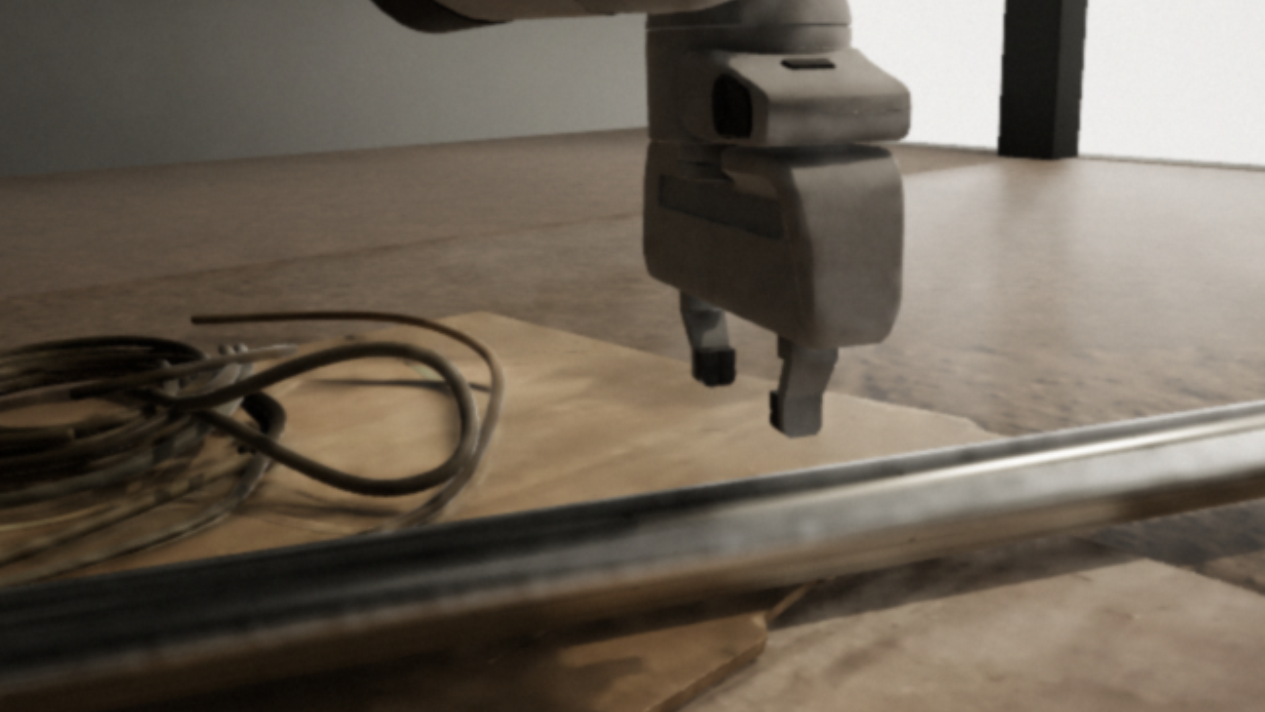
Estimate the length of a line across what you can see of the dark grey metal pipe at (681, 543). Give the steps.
Actual span ≈ 5.2 cm
Edges: (671, 487), (692, 602)
Apparent span = √((692 - 671)² + (602 - 487)²) = 117 px
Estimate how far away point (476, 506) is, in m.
0.70
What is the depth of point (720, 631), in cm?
54.6
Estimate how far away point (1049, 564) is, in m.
0.64
